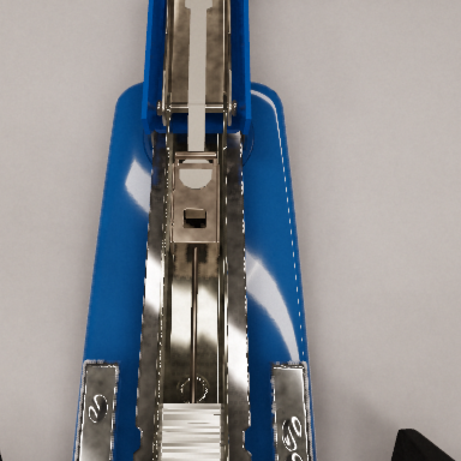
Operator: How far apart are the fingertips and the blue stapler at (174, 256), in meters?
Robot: The blue stapler at (174, 256) is located 0.047 m from the end effector's fingertips.
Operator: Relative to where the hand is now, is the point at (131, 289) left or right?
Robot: Horizontally, the point at (131, 289) is offset from the gripper to the left.
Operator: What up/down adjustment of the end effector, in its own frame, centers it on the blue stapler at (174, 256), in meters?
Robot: For the arm to point straight at the blue stapler at (174, 256), its up/down shift in gripper coordinates is 0.023 m up.
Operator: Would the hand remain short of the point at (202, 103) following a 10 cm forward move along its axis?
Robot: no
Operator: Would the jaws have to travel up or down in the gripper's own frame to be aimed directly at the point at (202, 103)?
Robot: To aim directly at the point at (202, 103), the end effector must shift, in its own frame, up.
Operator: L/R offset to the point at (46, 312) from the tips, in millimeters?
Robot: The sideways correction needed to align the end effector with the point at (46, 312) is 42 mm to the left.
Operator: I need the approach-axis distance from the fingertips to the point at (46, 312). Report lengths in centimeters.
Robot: Counting only the direction the gripper points, the point at (46, 312) is ahead of the jaw tips by 5.0 cm.
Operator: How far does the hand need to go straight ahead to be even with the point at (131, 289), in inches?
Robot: Projected onto the approach axis, the distance from the fingertips to the point at (131, 289) comes to 1.7 in.
